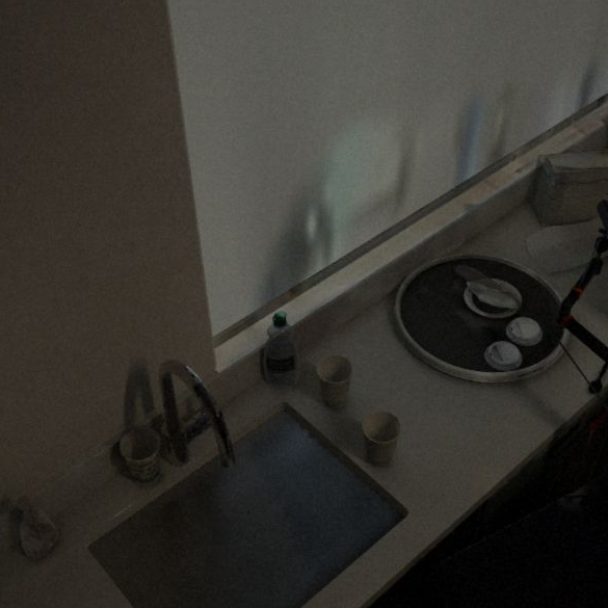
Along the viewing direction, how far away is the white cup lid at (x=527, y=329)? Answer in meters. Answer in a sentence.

The white cup lid at (x=527, y=329) lies at roughly 2.14 m from the camera.

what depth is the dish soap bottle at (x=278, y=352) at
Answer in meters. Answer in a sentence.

Relative to the camera, the dish soap bottle at (x=278, y=352) sits at a depth of 1.98 m.

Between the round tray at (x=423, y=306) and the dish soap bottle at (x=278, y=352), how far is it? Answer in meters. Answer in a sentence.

The vector from the dish soap bottle at (x=278, y=352) to the round tray at (x=423, y=306) has a length of 0.47 m.

